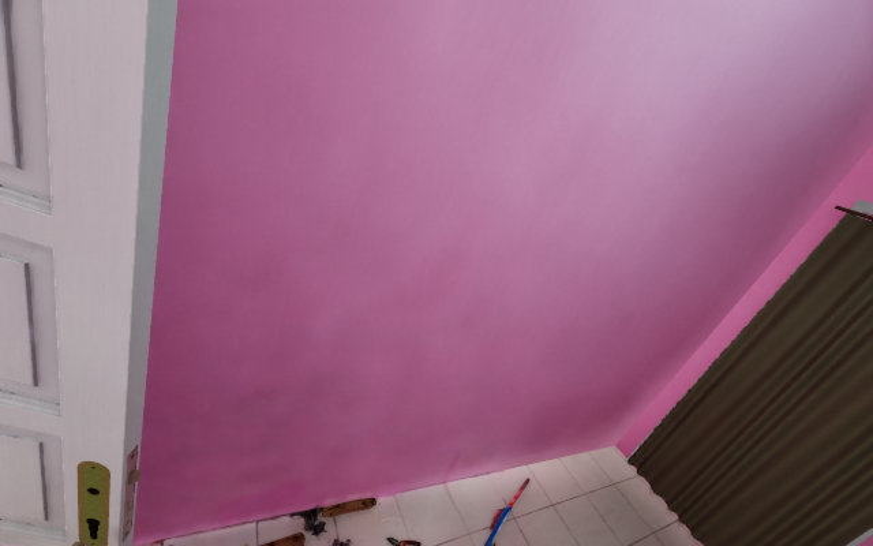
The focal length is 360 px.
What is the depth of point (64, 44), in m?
0.320
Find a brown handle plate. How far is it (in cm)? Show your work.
Pixel: (345, 508)
Edge pixels: (322, 512), (376, 501)
Size in the image = √((376 - 322)² + (512 - 501)²) = 55 px
Actual size ≈ 25.1 cm
Distance = focal length × actual size / size in the image = 360 × 25.1 / 55 = 164.3 cm
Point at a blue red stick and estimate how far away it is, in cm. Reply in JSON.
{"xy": [498, 516], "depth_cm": 184.8}
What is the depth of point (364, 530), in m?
1.569
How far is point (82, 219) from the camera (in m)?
0.387
